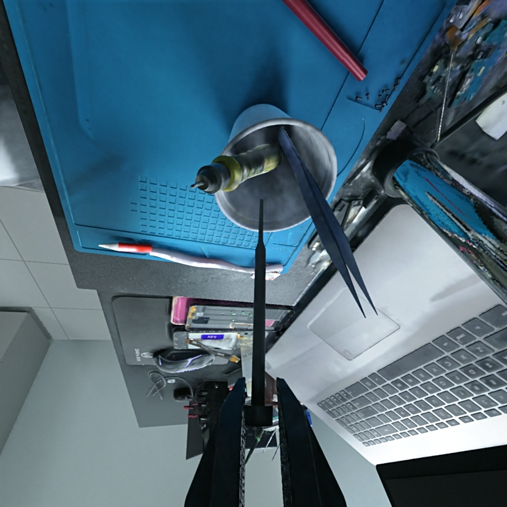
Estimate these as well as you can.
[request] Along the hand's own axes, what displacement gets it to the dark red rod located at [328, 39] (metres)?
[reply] 0.04 m to the right, 0.14 m up and 0.12 m forward
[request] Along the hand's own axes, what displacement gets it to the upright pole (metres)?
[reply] 0.12 m to the right, 0.06 m up and 0.08 m forward
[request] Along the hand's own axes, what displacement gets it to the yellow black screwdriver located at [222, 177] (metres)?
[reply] 0.01 m to the left, 0.08 m up and 0.03 m forward
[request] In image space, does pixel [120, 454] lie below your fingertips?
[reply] yes
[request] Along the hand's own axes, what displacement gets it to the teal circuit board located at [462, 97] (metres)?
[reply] 0.15 m to the right, 0.11 m up and 0.14 m forward
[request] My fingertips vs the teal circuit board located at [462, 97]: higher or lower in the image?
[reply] lower
